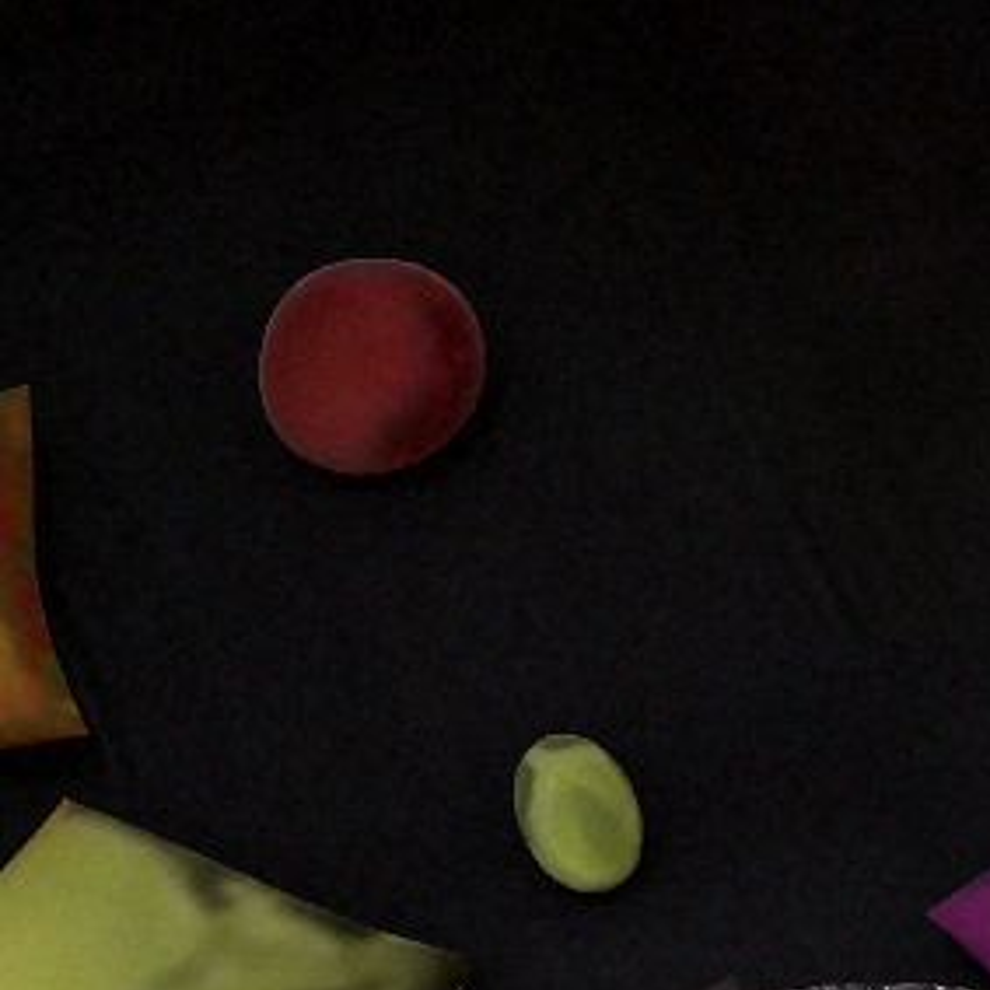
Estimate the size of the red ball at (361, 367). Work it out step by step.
True size ~ 3.3 cm
Edge pixels: (258, 367), (486, 367)
Size in the image = 486 - 258 = 228 px
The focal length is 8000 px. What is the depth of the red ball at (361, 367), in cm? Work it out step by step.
Distance = focal length * true size / size in the image = 8000 * 3.3 / 228 = 115.8 cm
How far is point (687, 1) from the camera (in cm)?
124.2
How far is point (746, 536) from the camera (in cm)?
116.6
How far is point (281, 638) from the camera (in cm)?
115.7
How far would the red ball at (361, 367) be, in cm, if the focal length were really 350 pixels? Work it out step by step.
Distance = focal length * true size / size in the image = 350 * 3.3 / 228 = 5.1 cm
